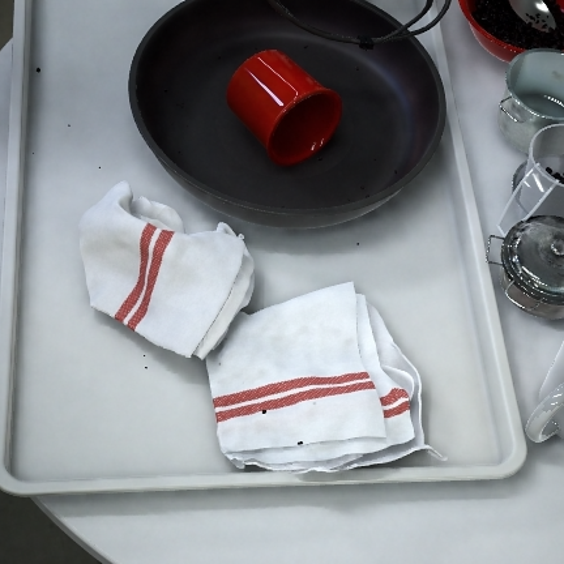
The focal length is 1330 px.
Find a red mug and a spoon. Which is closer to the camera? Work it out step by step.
Red mug: pixel (306, 125), depth ≈ 133.8 cm
Spoon: pixel (521, 9), depth ≈ 148.1 cm
Compare the depths: 133.8 < 148.1
Closer to the camera: red mug
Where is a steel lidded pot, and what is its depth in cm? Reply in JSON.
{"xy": [552, 307], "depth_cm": 124.9}
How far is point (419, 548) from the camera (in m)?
1.12
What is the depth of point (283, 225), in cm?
124.9
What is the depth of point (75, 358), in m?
1.17
